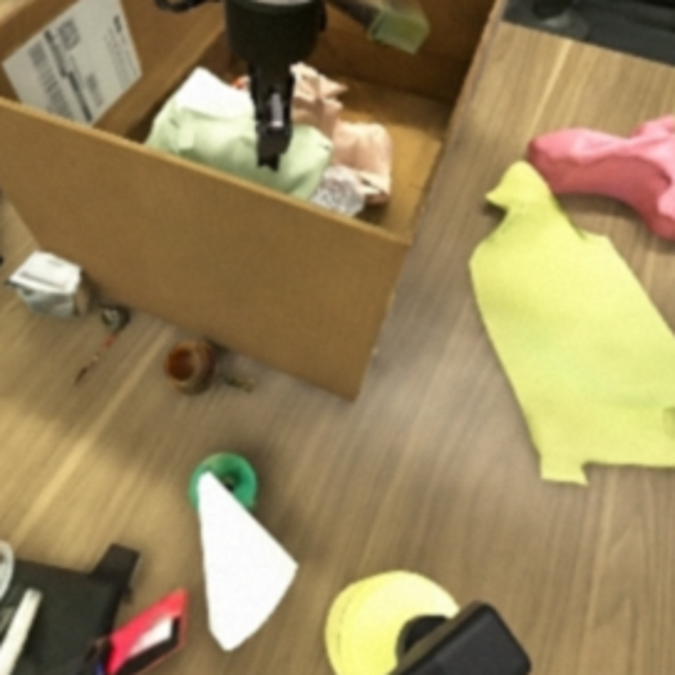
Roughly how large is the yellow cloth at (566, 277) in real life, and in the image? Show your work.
Real span ≈ 35.2 cm
Opposite edges: (523, 161), (637, 463)
Span in pixels = √((637 − 523)² + (463 − 161)²) = 323 px
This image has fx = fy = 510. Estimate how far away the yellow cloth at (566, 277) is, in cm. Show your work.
Distance from the camera = focal length × real span ÷ span in pixels = 510 × 35.2 ÷ 323 = 55.6 cm
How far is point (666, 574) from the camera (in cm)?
42.2
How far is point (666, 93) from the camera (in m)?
0.75
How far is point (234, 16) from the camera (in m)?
0.36
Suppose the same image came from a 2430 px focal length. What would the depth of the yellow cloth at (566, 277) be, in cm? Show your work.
Distance from the camera = focal length × real span ÷ span in pixels = 2430 × 35.2 ÷ 323 = 264.8 cm
